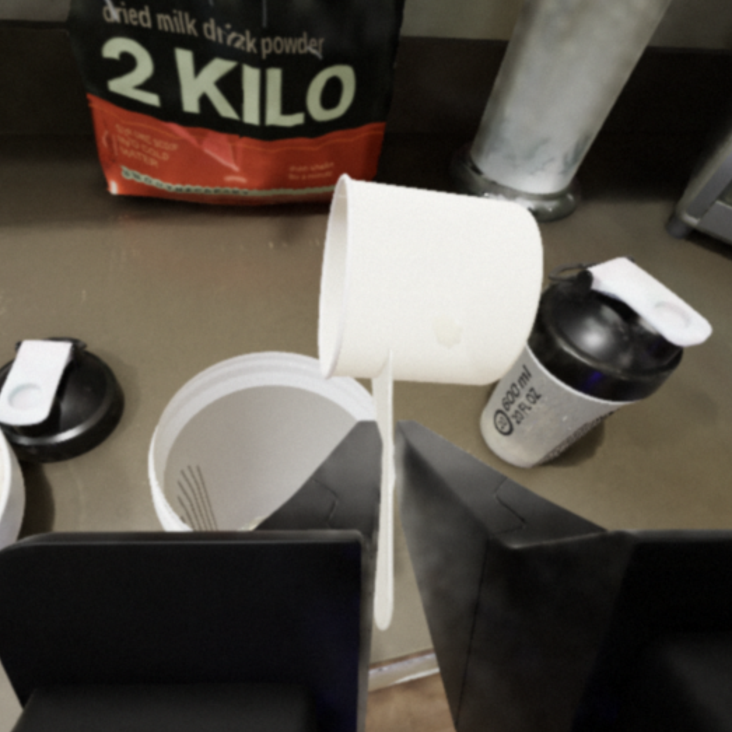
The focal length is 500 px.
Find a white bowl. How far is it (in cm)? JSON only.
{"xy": [3, 521], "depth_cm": 27.6}
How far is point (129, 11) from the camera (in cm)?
39.2
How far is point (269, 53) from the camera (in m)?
0.401
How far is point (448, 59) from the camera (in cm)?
61.4
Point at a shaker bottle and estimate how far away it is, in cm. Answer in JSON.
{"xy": [547, 416], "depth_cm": 34.8}
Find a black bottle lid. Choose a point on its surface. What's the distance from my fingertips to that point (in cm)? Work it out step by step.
Where the fingertips would meet: pixel (382, 443), depth ~ 11.0 cm
Black bottle lid: pixel (83, 399), depth ~ 36.4 cm
Ahead = object depth - fingertip depth = 36.4 - 11.0 = 25.4 cm
Right of the fingertips ~ -19.1 cm
Down from the fingertips ~ -2.5 cm
Straight-line distance = sqrt(ahead**2 + right**2 + down**2) = sqrt(25.4**2 + (-19.1)**2 + (-2.5)**2) = 31.9 cm
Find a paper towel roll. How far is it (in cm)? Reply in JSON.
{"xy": [577, 41], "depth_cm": 46.5}
